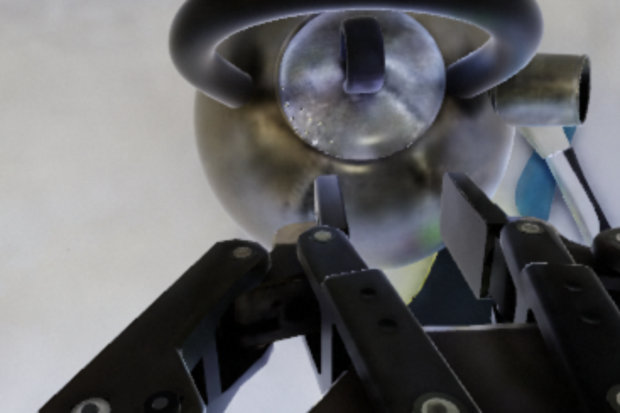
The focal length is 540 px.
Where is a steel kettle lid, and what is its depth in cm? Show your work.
Pixel: (338, 65)
Edge pixels: (278, 84), (445, 84)
Apparent size = 445 - 278 = 167 px
Physical size ≈ 7.5 cm
Distance from the camera = focal length · physical size / apparent size = 540 · 7.5 / 167 = 24.3 cm
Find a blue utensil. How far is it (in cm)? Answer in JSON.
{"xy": [531, 203], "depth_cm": 35.9}
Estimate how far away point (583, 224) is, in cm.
34.8
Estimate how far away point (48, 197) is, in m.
0.39
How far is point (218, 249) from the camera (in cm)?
11.9
